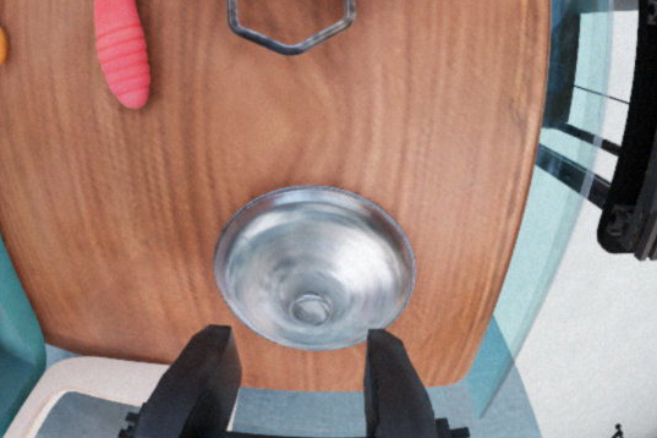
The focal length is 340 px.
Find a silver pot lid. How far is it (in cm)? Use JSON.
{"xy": [343, 286], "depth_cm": 13.8}
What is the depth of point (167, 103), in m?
0.12
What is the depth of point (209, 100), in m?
0.12
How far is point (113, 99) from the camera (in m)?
0.12
